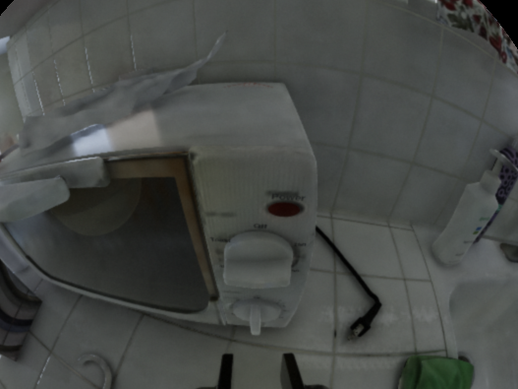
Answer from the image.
Which way is the white soap bottle at (466, 222) from the hand, and how far along each of the hand's axes? Right: 313 mm, up: 80 mm, forward: 99 mm.
In the gripper's frame, where vertically is the white napkin at (86, 111) compared with the gripper's line of pointing? Up: 171 mm.
Needed: the hand-frame displacement taking the fingertips to the white toaster oven at (102, 222). Left: 101 mm, up: 84 mm, forward: 15 mm.
